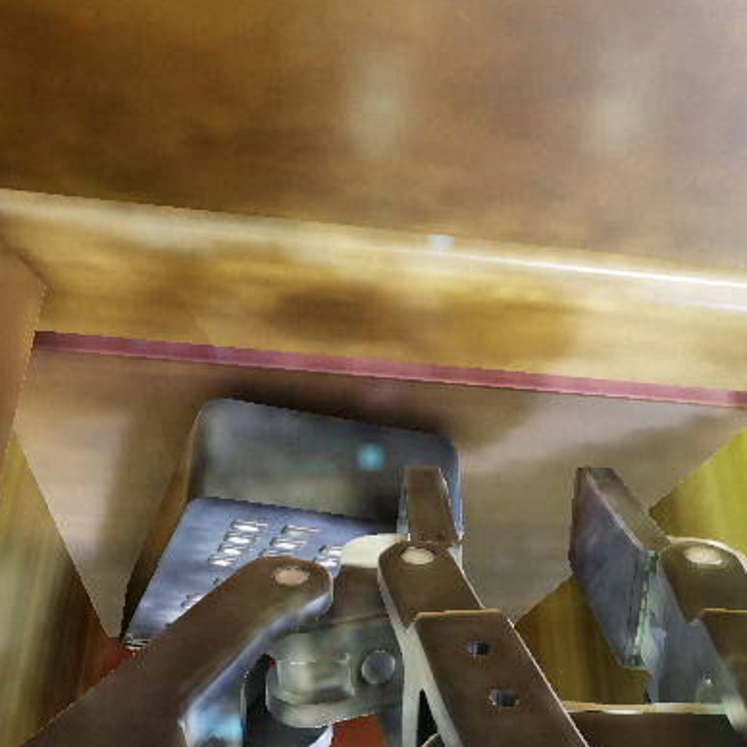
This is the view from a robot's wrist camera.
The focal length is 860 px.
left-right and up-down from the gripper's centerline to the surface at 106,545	105 millimeters to the left, 47 millimeters down
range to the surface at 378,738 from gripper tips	225 millimeters
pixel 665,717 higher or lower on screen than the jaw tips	lower
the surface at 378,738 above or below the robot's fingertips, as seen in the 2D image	below
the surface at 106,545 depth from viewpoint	263 millimeters
